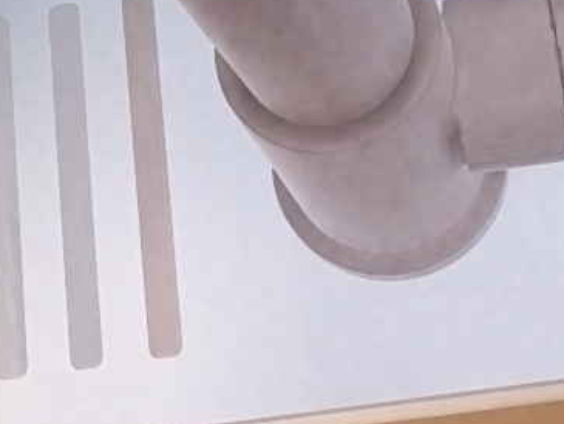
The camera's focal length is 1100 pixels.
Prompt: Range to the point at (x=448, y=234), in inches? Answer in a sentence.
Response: In camera coordinates, the point at (x=448, y=234) has a depth of 8.6in.

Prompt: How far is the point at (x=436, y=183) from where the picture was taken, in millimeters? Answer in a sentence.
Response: The camera is separated from the point at (x=436, y=183) by 190mm.

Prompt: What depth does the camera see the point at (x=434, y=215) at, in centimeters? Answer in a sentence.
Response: Along the camera's viewing axis, the point at (x=434, y=215) is 20.4cm out.

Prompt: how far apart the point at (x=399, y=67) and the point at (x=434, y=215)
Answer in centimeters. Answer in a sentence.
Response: The Euclidean distance from the point at (x=399, y=67) to the point at (x=434, y=215) measures 5.5cm.

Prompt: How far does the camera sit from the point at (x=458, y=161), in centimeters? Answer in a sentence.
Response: The distance from the camera to the point at (x=458, y=161) is 19.2cm.

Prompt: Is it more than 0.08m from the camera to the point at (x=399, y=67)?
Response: yes

